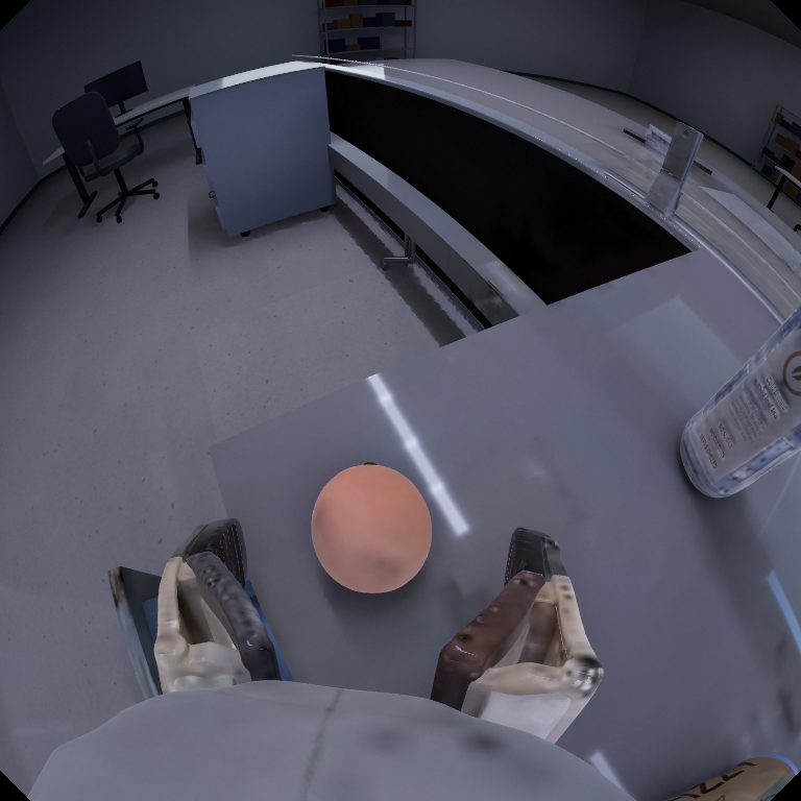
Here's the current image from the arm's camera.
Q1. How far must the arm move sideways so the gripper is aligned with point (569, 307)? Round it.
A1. right by 15 centimetres

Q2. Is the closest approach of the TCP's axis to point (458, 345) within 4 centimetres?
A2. no

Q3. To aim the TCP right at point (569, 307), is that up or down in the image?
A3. up

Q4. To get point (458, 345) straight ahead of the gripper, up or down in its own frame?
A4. up

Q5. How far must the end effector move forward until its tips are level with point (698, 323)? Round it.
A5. approx. 15 centimetres

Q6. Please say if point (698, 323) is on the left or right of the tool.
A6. right

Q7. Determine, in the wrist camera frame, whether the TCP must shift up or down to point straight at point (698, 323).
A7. up

